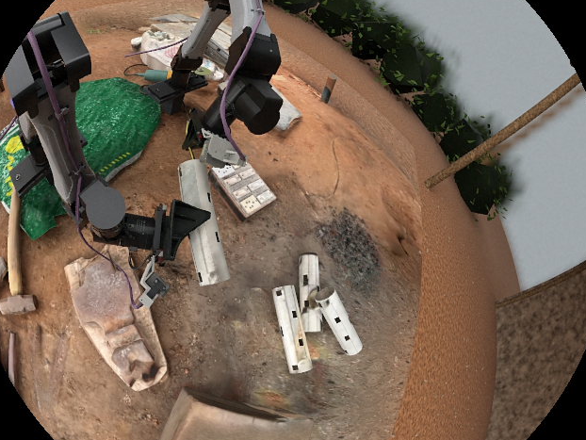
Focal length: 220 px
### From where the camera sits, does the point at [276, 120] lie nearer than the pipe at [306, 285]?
Yes.

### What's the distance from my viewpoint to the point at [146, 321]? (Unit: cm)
37.6 centimeters.

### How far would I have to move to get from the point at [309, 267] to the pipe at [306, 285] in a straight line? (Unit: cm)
5.5 centimeters.

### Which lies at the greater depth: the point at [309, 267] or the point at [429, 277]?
The point at [429, 277].

